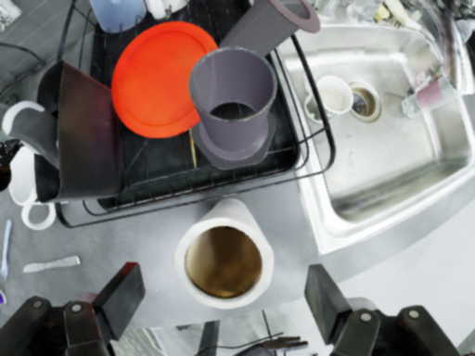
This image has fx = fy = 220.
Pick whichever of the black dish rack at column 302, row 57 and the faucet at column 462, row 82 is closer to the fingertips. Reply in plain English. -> It would be the black dish rack.
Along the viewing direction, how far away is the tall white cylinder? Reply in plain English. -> Maybe 15.8 cm.
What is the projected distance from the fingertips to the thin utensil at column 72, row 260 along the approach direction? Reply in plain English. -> 16.3 cm from the fingertips.
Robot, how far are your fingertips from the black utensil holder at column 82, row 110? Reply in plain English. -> The fingertips are 21.8 cm from the black utensil holder.
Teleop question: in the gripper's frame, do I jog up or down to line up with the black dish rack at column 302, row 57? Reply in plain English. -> In the gripper's frame, the vertical direction toward the black dish rack at column 302, row 57 is up.
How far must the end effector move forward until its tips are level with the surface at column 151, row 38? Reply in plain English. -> I'd say 15.7 cm.
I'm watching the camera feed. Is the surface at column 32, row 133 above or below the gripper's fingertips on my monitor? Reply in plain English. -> The surface at column 32, row 133 appears above the gripper's fingertips in the camera image.
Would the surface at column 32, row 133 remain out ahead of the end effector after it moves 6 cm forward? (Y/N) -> N.
